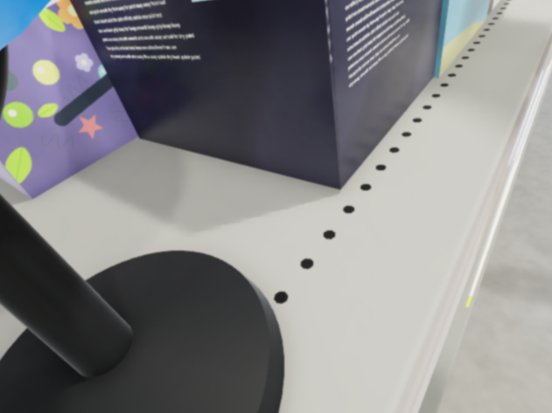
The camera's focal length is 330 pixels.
Q: How far does the white strip at (534, 97) lie from the point of view of this shot? (Unit: cm) Answer in a sentence.
A: The distance between the lens and the white strip at (534, 97) is 16.0 centimeters.
Q: Note to self: check how much farther the blue yellow slab at (471, 12) is from the camera than the point at (359, 161). (Unit: cm) Answer in a sentence.
A: The depth gap between the point at (359, 161) and the farther blue yellow slab at (471, 12) is 9.3 centimeters.
Q: please estimate depth for the point at (16, 74)
(Unit: cm) Answer in a sentence.
A: Relative to the camera, the point at (16, 74) sits at a depth of 18.1 centimeters.
Q: closer to camera: the point at (181, 269) or the point at (69, 5)? Answer in a sentence.
A: Between the point at (69, 5) and the point at (181, 269), the nearer to the camera turns out to be the point at (181, 269).
Q: Between the point at (15, 125) and the point at (332, 73), which is nearer the lens? Answer in a sentence.
A: Of the point at (332, 73) and the point at (15, 125), the shallower in depth is the point at (332, 73).
Q: If I drew a straight line from the white strip at (534, 97) to the blue yellow slab at (471, 12), how long would it be? (Unit: cm) Answer in a sentence.
A: The distance of the white strip at (534, 97) from the blue yellow slab at (471, 12) is about 13.7 centimeters.
Q: the depth at the point at (52, 402)? (Unit: cm) Answer in a sentence.
A: Relative to the camera, the point at (52, 402) sits at a depth of 8.5 centimeters.
